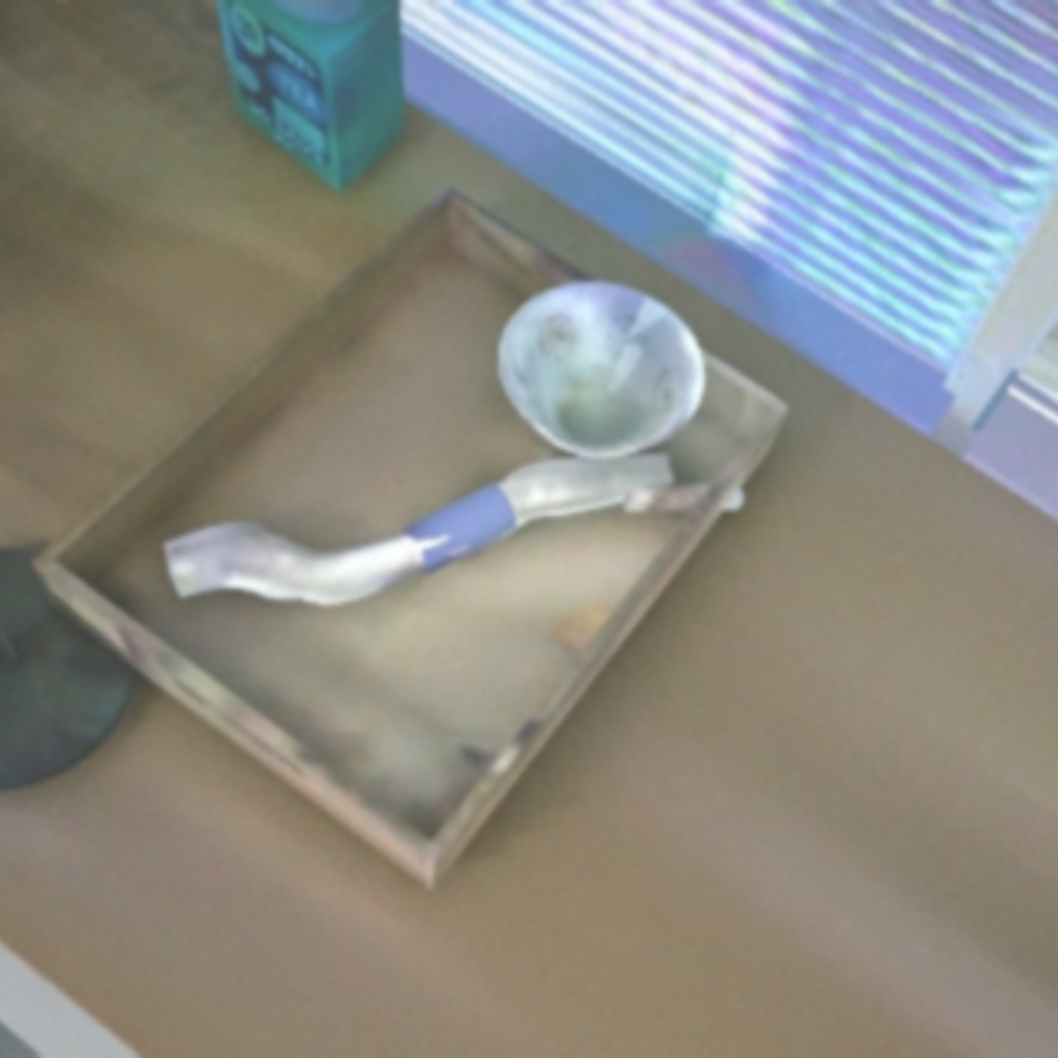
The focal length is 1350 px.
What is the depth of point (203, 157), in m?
1.015
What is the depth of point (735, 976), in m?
0.797
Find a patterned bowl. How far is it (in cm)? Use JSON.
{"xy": [636, 358], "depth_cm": 93.2}
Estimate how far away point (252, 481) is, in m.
0.880
